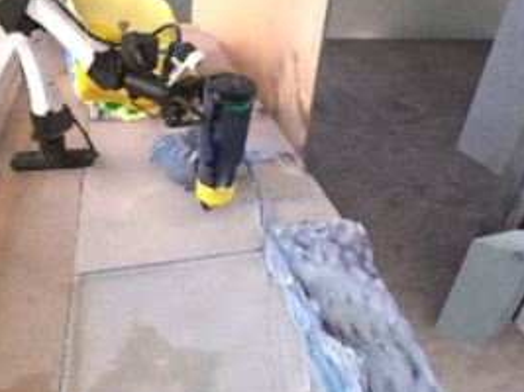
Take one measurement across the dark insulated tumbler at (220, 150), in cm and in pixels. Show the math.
Real size: about 8.9 cm
Edge pixels: (198, 146), (243, 155)
Apparent size = sqrt((243 - 198)^2 + (155 - 146)^2) = 46 px
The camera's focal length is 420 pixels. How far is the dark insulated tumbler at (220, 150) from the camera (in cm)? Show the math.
Distance = focal length * real size / apparent size = 420 * 8.9 / 46 = 81.3 cm
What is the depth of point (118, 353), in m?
0.67
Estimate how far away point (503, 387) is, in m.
1.57
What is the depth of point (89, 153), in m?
1.11
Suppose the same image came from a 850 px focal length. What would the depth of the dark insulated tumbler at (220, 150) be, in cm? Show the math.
Distance = focal length * real size / apparent size = 850 * 8.9 / 46 = 164.5 cm
